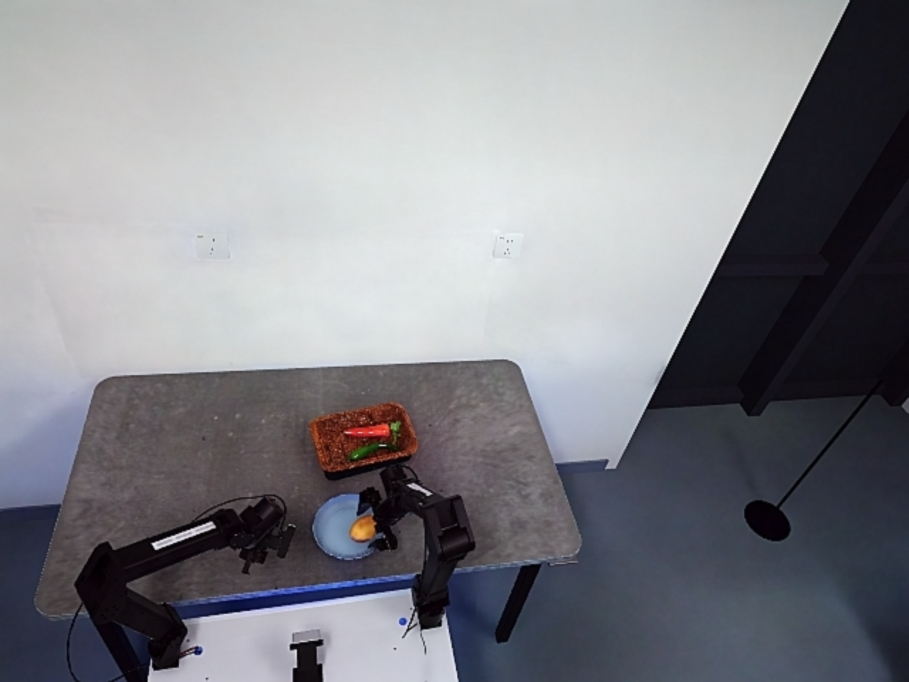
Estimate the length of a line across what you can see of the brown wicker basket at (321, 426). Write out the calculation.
Physical size: about 28.9 cm
Edge pixels: (315, 446), (411, 425)
Size in the image = sqrt((411 - 315)^2 + (446 - 425)^2) = 98 px
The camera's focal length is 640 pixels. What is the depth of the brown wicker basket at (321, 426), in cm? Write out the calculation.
Distance = focal length * physical size / size in the image = 640 * 28.9 / 98 = 188.7 cm
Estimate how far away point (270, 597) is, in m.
2.330
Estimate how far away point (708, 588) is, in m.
2.580
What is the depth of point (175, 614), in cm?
138.9
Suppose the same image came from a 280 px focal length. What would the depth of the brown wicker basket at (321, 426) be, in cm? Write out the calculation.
Distance = focal length * physical size / size in the image = 280 * 28.9 / 98 = 82.6 cm
